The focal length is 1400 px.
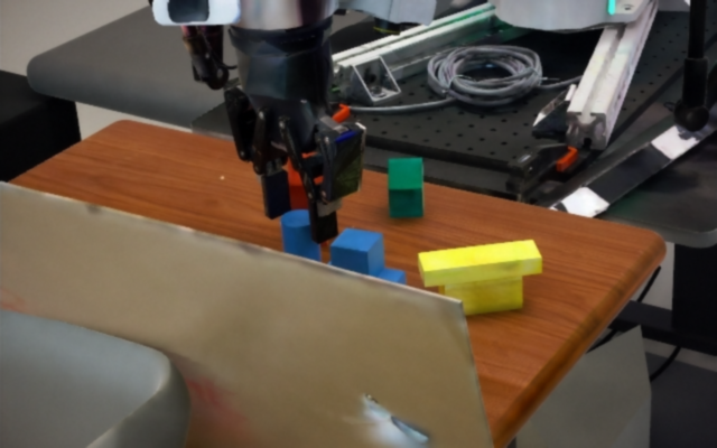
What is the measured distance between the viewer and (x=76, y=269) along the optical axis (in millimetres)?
978

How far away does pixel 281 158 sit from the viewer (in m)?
1.100

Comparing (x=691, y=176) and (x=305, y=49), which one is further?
(x=691, y=176)

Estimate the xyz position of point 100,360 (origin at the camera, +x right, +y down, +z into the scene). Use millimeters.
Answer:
(-189, 100, 1022)

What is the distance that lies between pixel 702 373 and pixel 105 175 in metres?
1.272

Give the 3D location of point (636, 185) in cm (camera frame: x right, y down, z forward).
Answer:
(26.3, -3.7, 131.9)

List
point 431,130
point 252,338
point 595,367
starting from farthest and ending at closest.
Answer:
point 595,367 > point 431,130 > point 252,338

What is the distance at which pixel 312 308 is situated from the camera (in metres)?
0.855

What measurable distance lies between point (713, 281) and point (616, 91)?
0.923 metres

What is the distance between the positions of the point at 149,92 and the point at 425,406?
1.475 m

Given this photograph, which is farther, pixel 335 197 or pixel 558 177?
pixel 558 177

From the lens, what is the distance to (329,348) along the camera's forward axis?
0.874 m

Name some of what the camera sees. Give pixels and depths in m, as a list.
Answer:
- coiled grey cable [517, 84]: 1.484 m
- green cube [401, 205]: 1.206 m
- yellow rectangular block [495, 298]: 1.059 m

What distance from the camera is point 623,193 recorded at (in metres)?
1.307

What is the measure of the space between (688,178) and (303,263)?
2.036ft

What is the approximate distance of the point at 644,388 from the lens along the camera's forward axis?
1974 millimetres

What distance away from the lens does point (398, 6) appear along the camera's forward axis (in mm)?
1007

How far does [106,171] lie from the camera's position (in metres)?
1.337
